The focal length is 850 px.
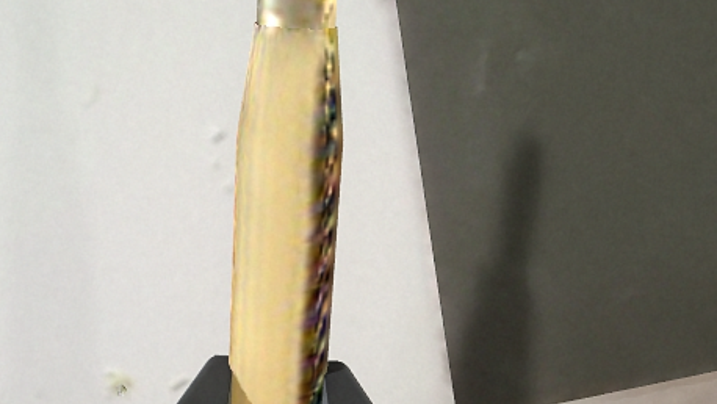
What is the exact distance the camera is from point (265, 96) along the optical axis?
9.3 centimetres

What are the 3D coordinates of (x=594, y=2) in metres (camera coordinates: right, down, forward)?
(0.040, -0.034, 0.149)

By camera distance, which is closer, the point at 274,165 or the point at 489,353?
the point at 274,165

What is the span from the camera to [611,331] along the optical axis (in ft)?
0.545

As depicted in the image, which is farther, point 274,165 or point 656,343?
point 656,343

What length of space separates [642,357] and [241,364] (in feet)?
0.311

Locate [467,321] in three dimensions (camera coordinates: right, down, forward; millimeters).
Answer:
(20, 23, 163)

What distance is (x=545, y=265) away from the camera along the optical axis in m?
0.161

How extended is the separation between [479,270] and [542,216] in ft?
0.049

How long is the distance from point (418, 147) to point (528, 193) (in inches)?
0.86

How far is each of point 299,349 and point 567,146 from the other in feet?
0.247

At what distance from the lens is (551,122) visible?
154mm

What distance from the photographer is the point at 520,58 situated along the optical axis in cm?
15.1

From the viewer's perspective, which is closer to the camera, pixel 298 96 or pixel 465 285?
pixel 298 96

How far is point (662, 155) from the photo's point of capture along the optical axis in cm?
15.8

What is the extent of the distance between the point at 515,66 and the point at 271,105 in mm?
70

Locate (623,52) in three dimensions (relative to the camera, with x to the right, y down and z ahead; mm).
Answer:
(45, -26, 152)

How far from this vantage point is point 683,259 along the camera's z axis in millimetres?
163

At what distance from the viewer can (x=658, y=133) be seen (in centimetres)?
15.6

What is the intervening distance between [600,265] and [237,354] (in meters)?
0.084

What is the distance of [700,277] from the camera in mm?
165
